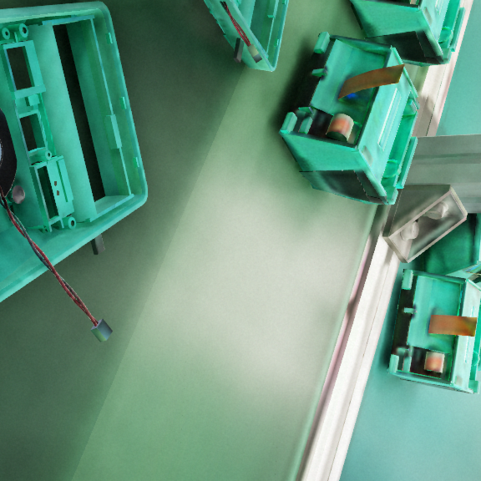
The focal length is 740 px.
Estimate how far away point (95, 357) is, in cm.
30.3
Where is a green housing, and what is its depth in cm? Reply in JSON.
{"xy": [16, 234], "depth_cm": 24.8}
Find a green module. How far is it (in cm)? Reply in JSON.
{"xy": [446, 347], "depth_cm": 49.5}
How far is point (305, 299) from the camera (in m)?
0.433
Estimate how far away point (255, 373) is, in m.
0.395
